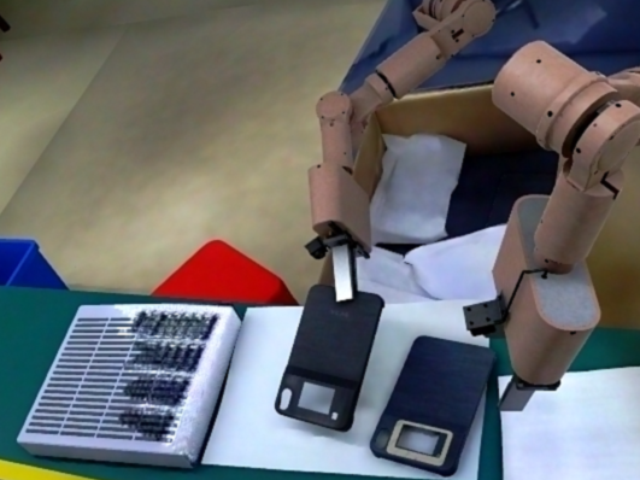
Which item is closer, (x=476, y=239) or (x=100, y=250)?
(x=476, y=239)

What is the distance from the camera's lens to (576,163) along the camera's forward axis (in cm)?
61.6

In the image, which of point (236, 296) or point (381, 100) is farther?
point (236, 296)

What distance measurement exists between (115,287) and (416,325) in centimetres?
161.3

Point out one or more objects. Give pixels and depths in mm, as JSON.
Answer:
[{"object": "navy blue phone case", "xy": [438, 374], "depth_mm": 1143}, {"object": "black phone case", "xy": [347, 333], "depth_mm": 1147}]

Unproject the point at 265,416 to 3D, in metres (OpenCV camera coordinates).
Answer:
(-0.083, 0.268, 1.197)

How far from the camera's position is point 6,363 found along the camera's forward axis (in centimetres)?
145.7

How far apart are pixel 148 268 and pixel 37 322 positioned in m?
1.117

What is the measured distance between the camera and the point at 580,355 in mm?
1115

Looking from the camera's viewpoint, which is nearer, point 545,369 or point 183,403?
point 545,369

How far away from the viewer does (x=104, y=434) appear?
1.207 m

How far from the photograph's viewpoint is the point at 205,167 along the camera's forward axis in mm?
2899

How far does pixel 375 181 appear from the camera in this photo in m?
1.672

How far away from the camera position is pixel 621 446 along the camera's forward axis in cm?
99.2

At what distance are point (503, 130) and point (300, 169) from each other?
1149 mm

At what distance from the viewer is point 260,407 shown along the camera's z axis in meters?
1.211

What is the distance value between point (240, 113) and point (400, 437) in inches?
83.86

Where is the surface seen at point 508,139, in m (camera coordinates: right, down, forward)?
(0.380, -0.204, 1.670)
